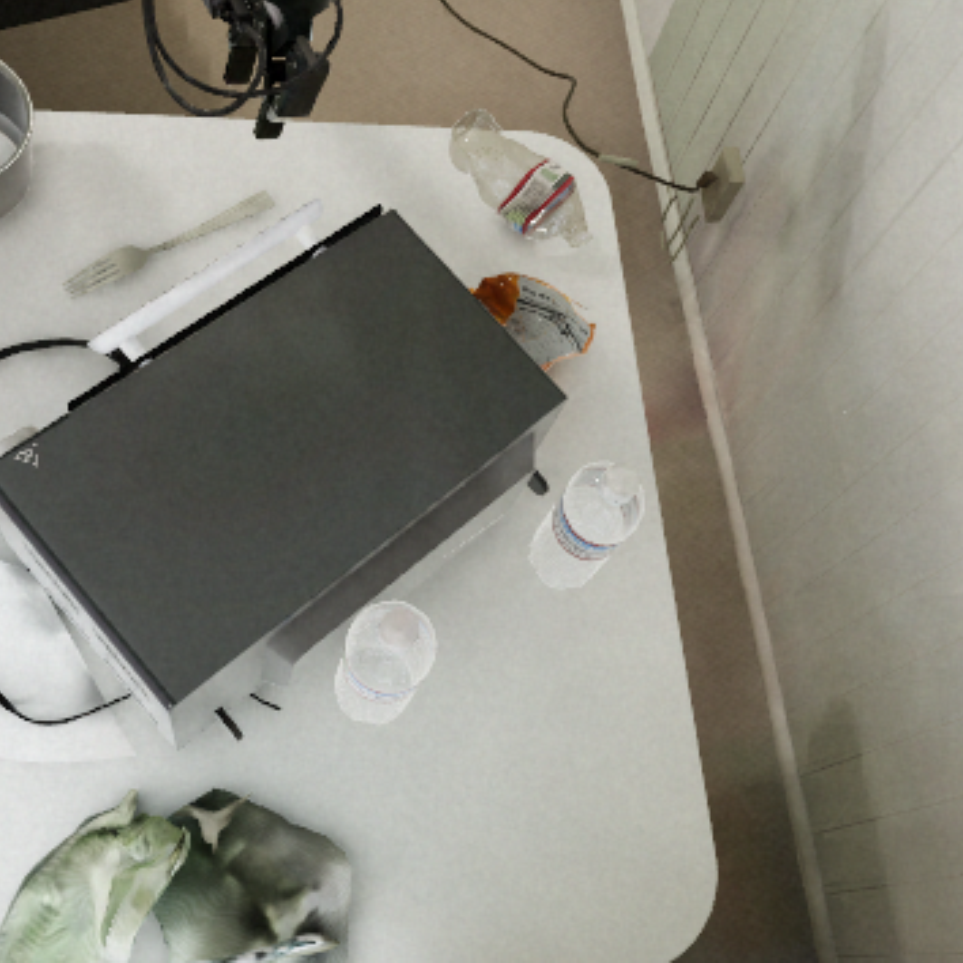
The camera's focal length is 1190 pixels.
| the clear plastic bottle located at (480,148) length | 6.7 in. |
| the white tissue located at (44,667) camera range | 36.4 in. |
